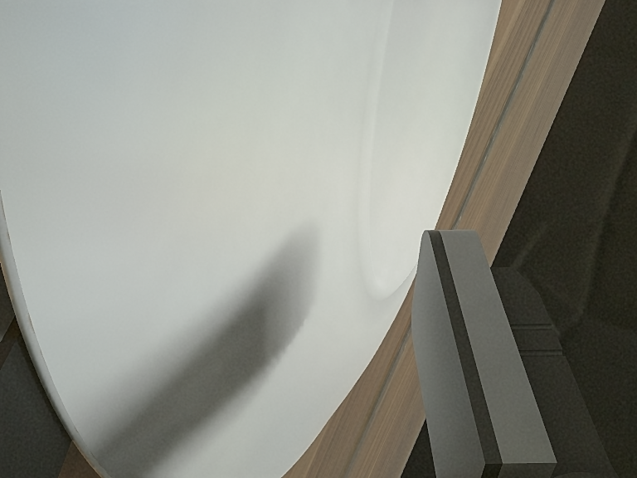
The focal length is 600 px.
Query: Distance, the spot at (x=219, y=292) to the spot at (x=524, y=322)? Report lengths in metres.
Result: 0.04 m
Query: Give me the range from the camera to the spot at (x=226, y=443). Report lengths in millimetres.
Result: 110 mm
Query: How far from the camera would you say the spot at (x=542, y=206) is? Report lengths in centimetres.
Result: 67 cm
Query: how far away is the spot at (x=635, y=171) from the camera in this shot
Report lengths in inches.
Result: 25 in
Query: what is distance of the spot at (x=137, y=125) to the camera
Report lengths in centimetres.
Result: 6 cm
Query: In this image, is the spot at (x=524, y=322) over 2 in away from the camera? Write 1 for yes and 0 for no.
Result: 1
